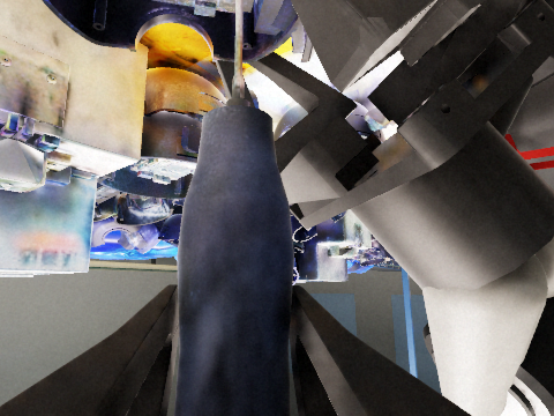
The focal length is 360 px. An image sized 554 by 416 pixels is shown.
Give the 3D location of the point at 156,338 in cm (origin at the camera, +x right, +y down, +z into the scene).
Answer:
(-2.8, 3.0, 8.1)

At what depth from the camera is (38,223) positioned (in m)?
0.20

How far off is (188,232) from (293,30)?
0.11 meters

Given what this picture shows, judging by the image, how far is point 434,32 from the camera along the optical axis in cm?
8.8

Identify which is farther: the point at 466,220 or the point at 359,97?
the point at 359,97

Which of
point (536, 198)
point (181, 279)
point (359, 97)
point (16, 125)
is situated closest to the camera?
point (181, 279)

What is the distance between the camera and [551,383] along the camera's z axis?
0.452ft

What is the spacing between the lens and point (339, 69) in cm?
8.7

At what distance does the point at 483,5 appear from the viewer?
102 mm

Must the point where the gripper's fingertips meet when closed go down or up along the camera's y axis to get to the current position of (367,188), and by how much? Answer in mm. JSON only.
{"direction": "up", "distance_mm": 35}

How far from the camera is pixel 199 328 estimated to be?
0.296 ft

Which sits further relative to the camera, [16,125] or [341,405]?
[16,125]

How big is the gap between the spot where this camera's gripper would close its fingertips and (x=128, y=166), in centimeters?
21.8

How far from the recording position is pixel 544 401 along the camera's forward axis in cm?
13.8

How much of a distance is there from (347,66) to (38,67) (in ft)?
0.52

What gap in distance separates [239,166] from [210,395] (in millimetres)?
58

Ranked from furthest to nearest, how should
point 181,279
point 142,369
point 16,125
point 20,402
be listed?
point 16,125 > point 181,279 > point 142,369 > point 20,402

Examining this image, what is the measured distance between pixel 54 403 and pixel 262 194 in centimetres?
6.4

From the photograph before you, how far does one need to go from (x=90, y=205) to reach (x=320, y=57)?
0.20 m

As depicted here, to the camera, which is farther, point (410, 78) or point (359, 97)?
point (359, 97)

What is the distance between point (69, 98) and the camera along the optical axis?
0.18m

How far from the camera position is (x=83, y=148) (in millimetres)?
184

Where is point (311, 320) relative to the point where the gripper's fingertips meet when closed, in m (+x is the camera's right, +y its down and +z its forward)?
(0.021, -0.003, -0.028)

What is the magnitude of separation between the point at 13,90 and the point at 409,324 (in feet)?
6.37

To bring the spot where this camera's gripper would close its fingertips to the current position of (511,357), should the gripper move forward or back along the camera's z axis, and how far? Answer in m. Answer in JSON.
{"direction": "forward", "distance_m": 0.019}

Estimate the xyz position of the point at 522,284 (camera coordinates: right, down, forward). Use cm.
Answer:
(7.8, 2.4, 12.0)

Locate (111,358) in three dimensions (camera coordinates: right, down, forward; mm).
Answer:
(-30, 27, 64)
